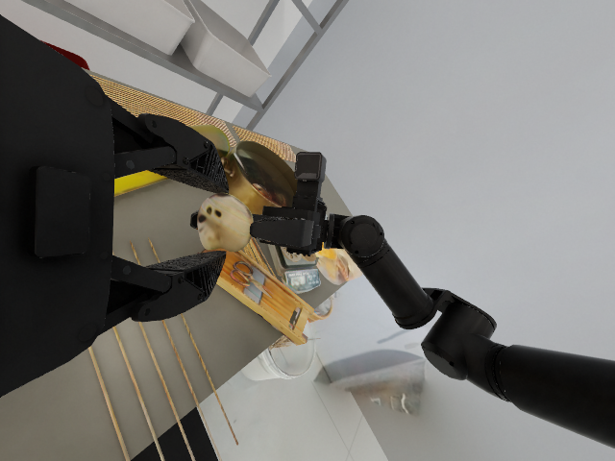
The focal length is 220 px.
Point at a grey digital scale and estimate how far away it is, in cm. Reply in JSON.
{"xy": [308, 277], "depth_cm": 67.6}
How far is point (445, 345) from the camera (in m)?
0.36
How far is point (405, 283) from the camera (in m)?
0.39
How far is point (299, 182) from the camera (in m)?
0.37
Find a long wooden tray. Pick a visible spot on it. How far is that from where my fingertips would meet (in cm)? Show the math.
Where the fingertips would meet: pixel (224, 222), depth ≈ 19.6 cm
Long wooden tray: pixel (287, 300), depth ≈ 55.3 cm
Forward = object depth - fingertip depth = 55.3 - 19.6 = 35.7 cm
Right of the fingertips ≈ 2.5 cm
Down from the fingertips ≈ 18.6 cm
Distance = √(forward² + right² + down²) = √(35.7² + 2.5² + 18.6²) = 40.3 cm
